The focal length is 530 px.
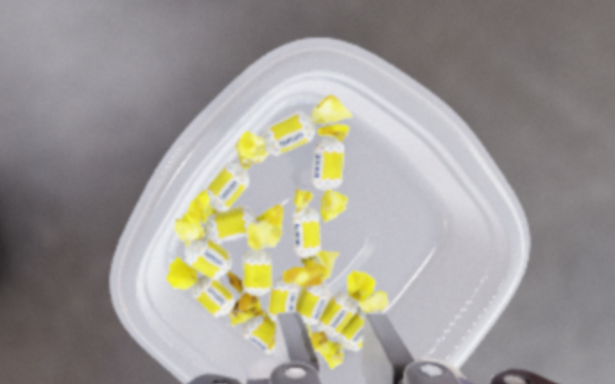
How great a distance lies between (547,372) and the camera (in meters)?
0.331

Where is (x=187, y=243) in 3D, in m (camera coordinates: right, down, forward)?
(-0.063, 0.027, 0.272)

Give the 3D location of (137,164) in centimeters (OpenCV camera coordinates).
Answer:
(-8.9, -1.3, 27.8)

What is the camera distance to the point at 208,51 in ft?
0.892

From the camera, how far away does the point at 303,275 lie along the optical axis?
280 millimetres

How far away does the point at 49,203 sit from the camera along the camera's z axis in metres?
0.276

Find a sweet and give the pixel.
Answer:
(321, 178)

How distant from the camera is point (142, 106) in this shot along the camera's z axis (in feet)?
0.895

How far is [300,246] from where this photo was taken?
0.923ft

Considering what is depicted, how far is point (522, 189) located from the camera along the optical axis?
305 millimetres

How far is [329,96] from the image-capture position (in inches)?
10.53
